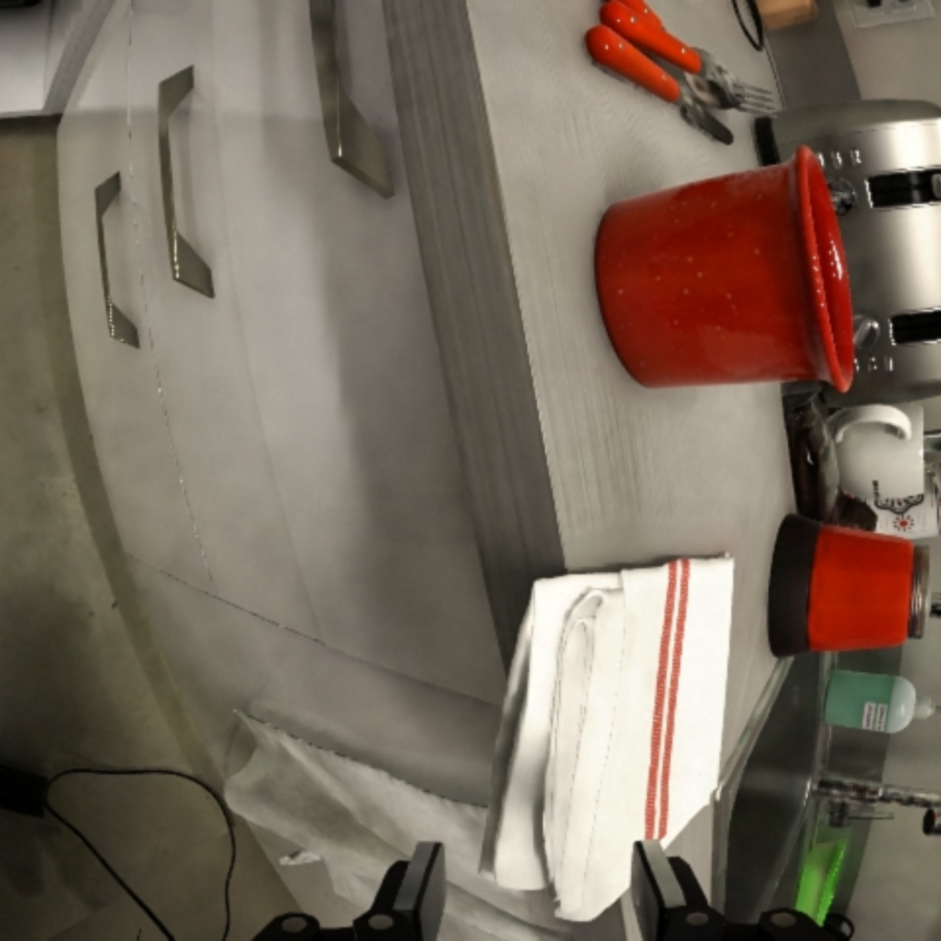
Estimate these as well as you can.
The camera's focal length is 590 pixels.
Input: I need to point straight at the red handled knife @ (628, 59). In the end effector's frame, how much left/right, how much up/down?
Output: Go 40 mm to the right and 298 mm up.
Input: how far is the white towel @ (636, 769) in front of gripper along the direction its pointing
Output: Something like 74 mm.
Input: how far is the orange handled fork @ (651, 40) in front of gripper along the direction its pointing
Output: Something like 58 mm.
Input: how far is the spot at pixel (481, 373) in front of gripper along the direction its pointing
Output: Something like 28 mm.
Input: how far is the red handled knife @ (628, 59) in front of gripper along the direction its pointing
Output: Something like 43 mm.
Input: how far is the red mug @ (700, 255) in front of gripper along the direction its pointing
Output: Something like 16 mm.
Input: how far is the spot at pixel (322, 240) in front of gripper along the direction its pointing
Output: Something like 95 mm.
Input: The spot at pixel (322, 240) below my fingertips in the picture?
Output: No.
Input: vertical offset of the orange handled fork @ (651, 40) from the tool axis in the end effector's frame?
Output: The TCP, moving up or down in the tool frame to center on the orange handled fork @ (651, 40), needs to go 330 mm up.
